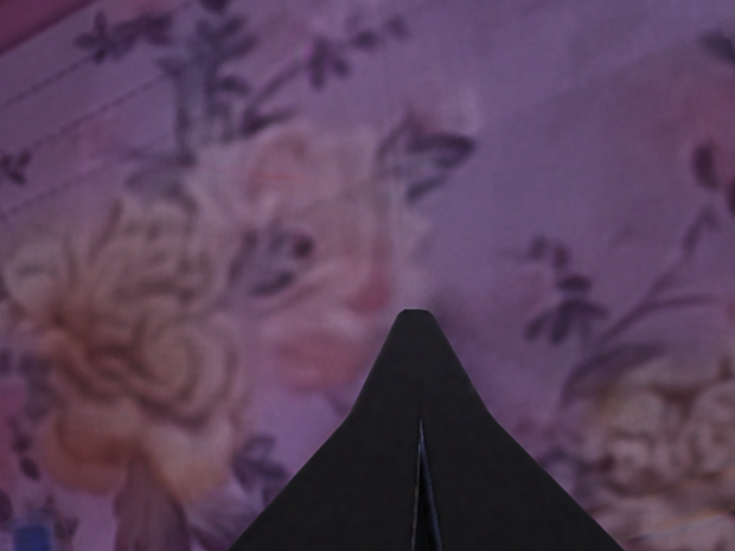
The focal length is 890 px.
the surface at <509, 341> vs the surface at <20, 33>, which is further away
The surface at <20, 33>
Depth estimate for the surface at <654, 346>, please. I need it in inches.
5.0 in
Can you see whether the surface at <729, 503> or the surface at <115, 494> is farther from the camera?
The surface at <115, 494>
